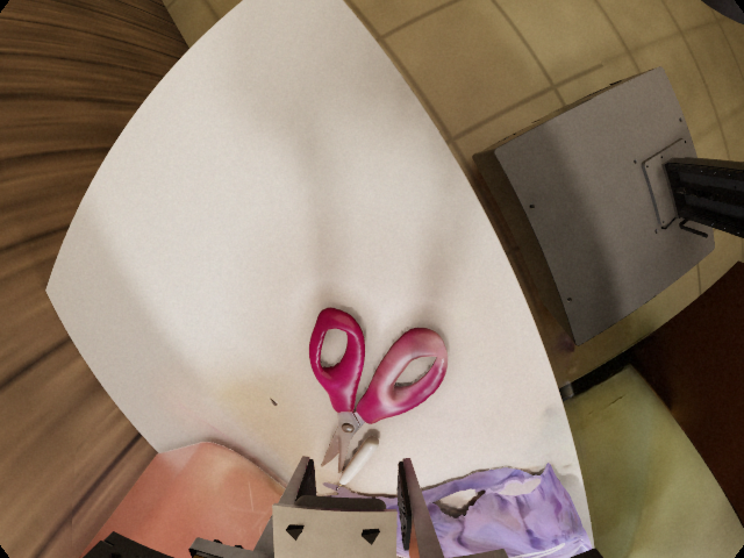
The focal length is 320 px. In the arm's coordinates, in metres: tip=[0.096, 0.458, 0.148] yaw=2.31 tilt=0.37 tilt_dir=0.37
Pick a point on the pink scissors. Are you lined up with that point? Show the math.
Pink scissors: at (374, 407)
Spot straight below the gripper: (370, 412)
Gap right in the picture ≈ 0.003 m
Gap up in the picture ≈ 0.004 m
Picture right, in the arm's axes = (cos(yaw), sin(yaw)) = (cos(2.31), sin(2.31)) = (-0.674, 0.739)
Picture up, in the arm's axes = (-sin(yaw), cos(yaw)) = (-0.739, -0.674)
Move = gap right · picture right + gap up · picture up = 0.003 · (-0.674, 0.739) + 0.004 · (-0.739, -0.674) = (-0.005, 0.000) m
Goal = tip + move = (0.096, 0.458) + (-0.005, 0.000) = (0.091, 0.458) m
Distance to move = √((-0.005)² + 0.000²) = 0.005 m
Lined up (within 0.02 m)? 0.005 < 0.02, so yes
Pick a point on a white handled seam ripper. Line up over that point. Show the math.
White handled seam ripper: at (371, 446)
Spot straight below the gripper: (370, 412)
Gap right in the picture ≈ 0.000 m
Gap up in the picture ≈ -0.034 m
Picture right, in the arm's axes = (cos(yaw), sin(yaw)) = (cos(2.31), sin(2.31)) = (-0.674, 0.739)
Picture up, in the arm's axes = (-sin(yaw), cos(yaw)) = (-0.739, -0.674)
Move = gap right · picture right + gap up · picture up = 0.000 · (-0.674, 0.739) + (-0.034) · (-0.739, -0.674) = (0.025, 0.023) m
Goal = tip + move = (0.096, 0.458) + (0.025, 0.023) = (0.121, 0.481) m
Distance to move = √(0.025² + 0.023²) = 0.034 m
Lined up already (within 0.02 m)? 0.034 ≥ 0.02, so no
